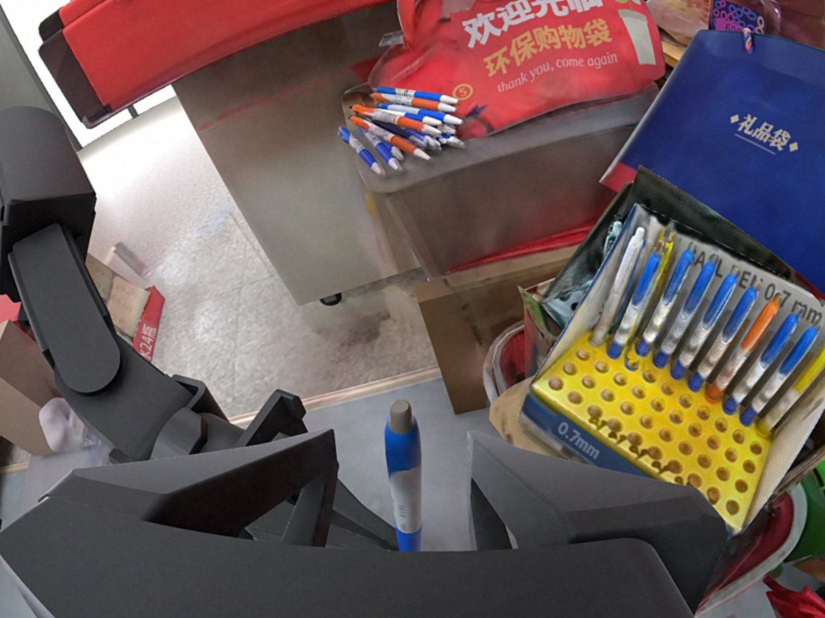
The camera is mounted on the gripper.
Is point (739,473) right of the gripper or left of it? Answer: Looks like right.
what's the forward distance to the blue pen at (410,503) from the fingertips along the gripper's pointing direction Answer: About 1.0cm.
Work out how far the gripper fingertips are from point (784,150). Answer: The fingertips are 35.0cm from point (784,150).
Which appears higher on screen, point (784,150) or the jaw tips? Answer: Point (784,150) is higher in the picture.
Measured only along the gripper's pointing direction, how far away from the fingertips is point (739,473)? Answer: Roughly 9.7cm ahead of the tips.
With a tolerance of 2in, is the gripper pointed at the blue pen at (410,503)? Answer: Yes.
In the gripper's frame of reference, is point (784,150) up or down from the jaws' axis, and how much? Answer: The gripper should go 12.7cm up.
